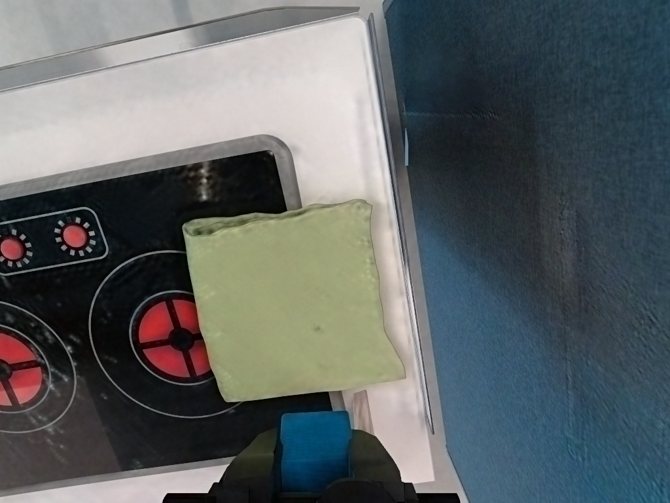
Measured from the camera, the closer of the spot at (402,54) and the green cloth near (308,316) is the green cloth near (308,316).
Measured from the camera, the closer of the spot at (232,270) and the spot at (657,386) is the spot at (232,270).
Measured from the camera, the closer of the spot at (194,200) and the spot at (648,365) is the spot at (194,200).
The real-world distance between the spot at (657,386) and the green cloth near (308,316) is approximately 222 mm.
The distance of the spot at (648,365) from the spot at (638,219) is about 94 mm.
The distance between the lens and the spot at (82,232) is 229 mm.
